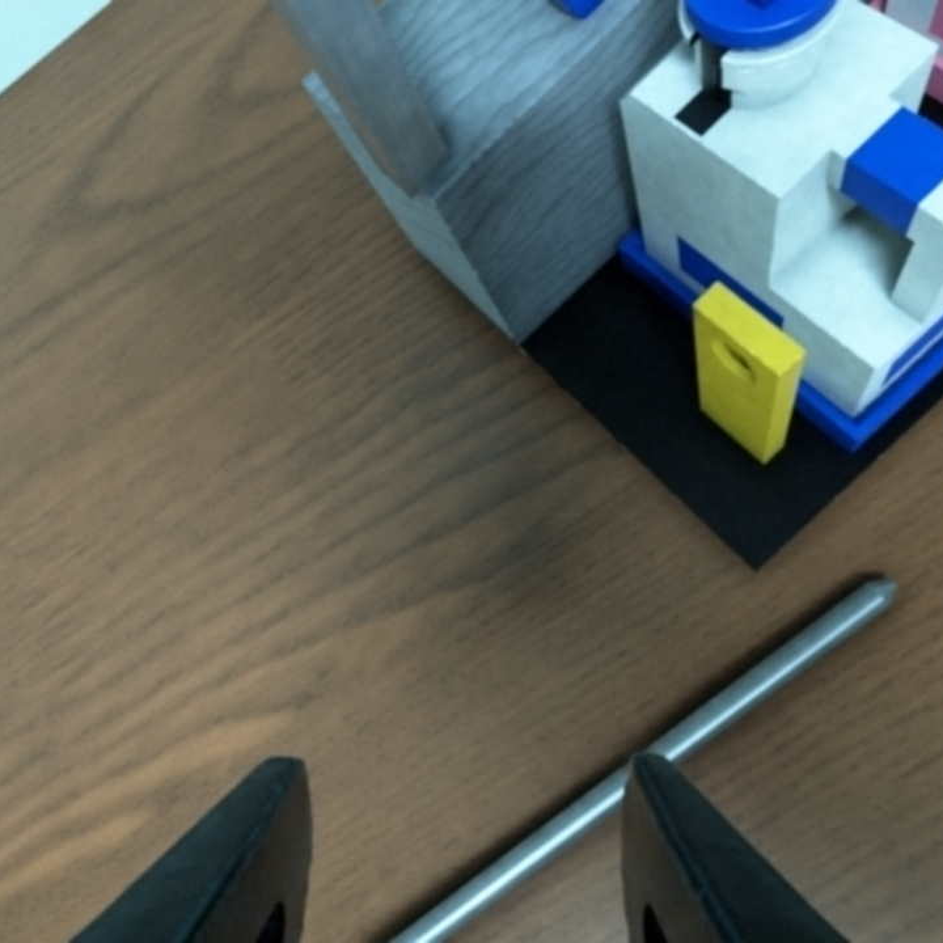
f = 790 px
In this wrist-cam shot, is the metal rod located at x=766, y=669 on the left or the right side of the fingers? Right
Which of the spot at x=136, y=129 and the spot at x=938, y=576 is closer to the fingertips? The spot at x=938, y=576
I need the approach-axis distance from the fingertips to the metal rod located at x=766, y=669. Around 108mm
